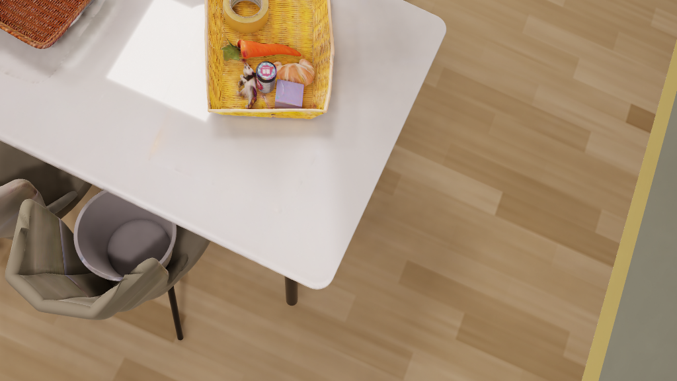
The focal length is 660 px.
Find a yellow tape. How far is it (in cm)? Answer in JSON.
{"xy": [247, 21], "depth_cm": 160.2}
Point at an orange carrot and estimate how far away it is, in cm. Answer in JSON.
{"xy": [263, 50], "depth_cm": 160.6}
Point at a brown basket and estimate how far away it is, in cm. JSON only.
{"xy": [51, 38], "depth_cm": 151.7}
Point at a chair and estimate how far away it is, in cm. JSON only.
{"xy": [52, 260], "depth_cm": 146.1}
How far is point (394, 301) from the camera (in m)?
2.257
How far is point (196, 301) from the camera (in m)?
2.178
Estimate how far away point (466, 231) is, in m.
2.364
